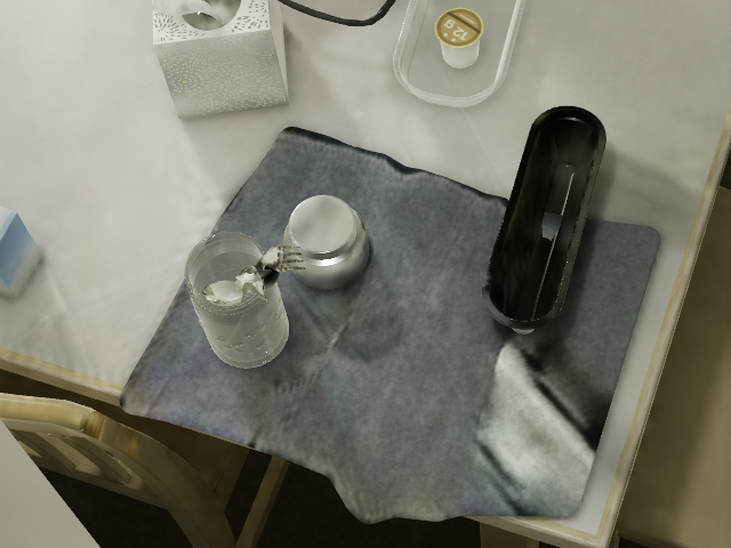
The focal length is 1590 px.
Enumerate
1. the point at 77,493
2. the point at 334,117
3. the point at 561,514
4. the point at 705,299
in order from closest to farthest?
the point at 561,514 → the point at 334,117 → the point at 705,299 → the point at 77,493

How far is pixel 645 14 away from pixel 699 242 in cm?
26.6

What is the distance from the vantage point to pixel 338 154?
5.134ft

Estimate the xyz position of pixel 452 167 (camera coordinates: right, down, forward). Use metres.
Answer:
(0.086, -0.105, 1.559)

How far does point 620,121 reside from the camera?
1566 mm

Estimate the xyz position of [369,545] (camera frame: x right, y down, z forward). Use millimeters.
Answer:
(5, 371, 2175)

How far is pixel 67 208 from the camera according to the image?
62.06 inches

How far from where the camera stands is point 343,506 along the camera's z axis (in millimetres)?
2204

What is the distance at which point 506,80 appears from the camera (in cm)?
160.0

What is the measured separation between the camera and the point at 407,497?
140.4cm

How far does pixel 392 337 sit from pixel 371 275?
2.64 inches

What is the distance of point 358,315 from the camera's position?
148.7 centimetres

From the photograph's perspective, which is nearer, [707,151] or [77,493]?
[707,151]

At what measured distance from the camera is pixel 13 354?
59.37 inches

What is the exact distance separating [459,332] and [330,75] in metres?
0.32

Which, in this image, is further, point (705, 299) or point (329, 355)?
point (705, 299)

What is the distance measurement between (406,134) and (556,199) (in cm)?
16.8
